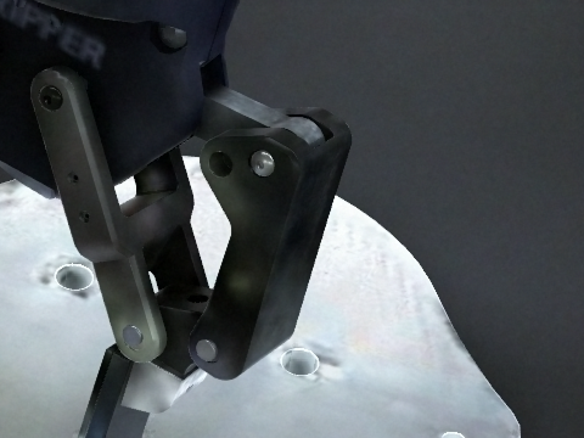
* **farther target (the spot at pixel (x=117, y=132), the spot at pixel (x=577, y=396)):** The spot at pixel (x=577, y=396).
* **the spot at pixel (x=40, y=320) depth:** 59.2 centimetres.
* **more distant: the spot at pixel (x=498, y=73) or the spot at pixel (x=230, y=180):** The spot at pixel (x=498, y=73).
* **the spot at pixel (x=498, y=73)–the spot at pixel (x=357, y=128) distance:** 6.3 centimetres.
* **the spot at pixel (x=527, y=302) distance from viewpoint:** 65.1 centimetres.
